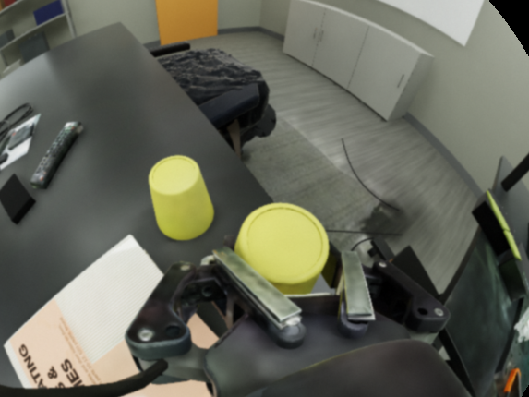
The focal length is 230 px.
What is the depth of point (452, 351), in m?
0.134
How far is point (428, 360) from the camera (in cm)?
3.1
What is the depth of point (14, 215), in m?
0.268
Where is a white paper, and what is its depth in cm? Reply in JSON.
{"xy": [24, 148], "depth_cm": 37.6}
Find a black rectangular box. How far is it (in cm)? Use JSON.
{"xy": [10, 192], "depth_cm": 29.1}
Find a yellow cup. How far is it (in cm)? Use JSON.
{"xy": [183, 179], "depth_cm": 22.9}
